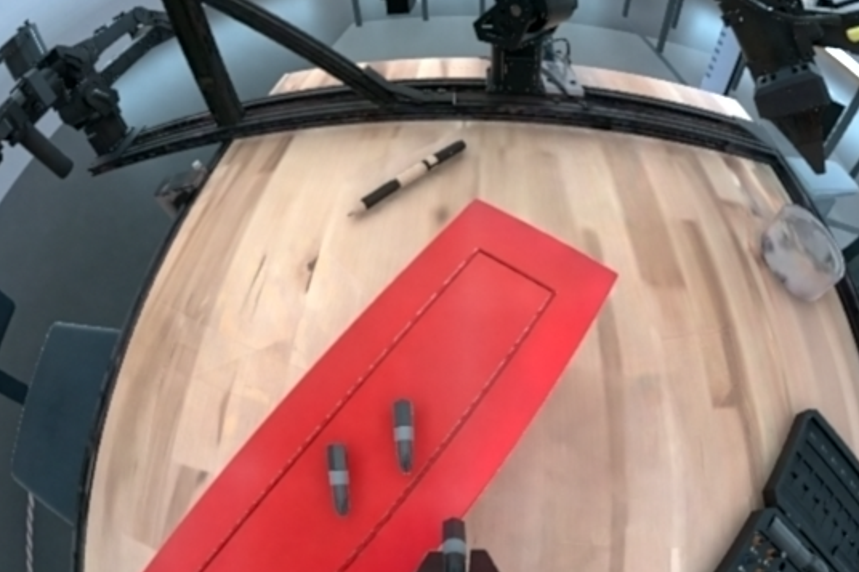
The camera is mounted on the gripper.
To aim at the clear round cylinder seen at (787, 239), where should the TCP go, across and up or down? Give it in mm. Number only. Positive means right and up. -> 310, 108
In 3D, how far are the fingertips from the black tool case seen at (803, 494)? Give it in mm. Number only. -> 285
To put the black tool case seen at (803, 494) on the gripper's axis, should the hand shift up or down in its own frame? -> down
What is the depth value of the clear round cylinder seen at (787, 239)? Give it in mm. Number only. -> 254
